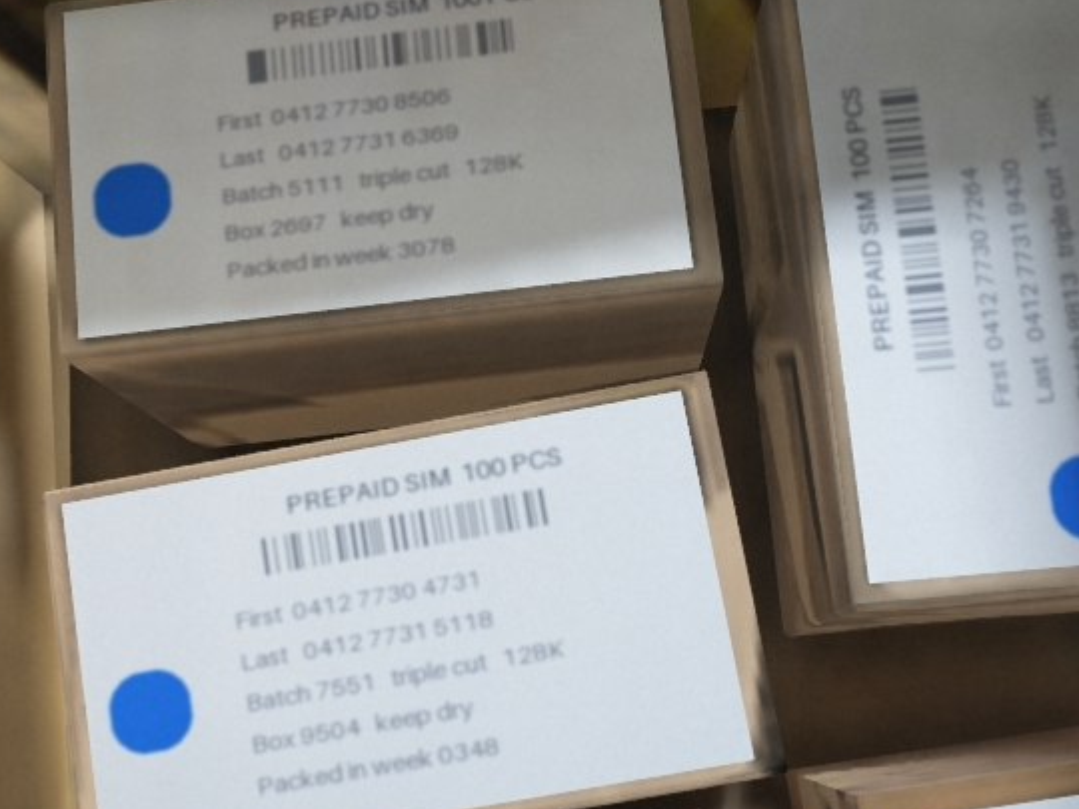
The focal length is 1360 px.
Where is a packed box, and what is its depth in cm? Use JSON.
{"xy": [308, 624], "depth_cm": 16.1}
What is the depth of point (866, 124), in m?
0.166
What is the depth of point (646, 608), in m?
0.159
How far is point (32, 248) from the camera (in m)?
0.232
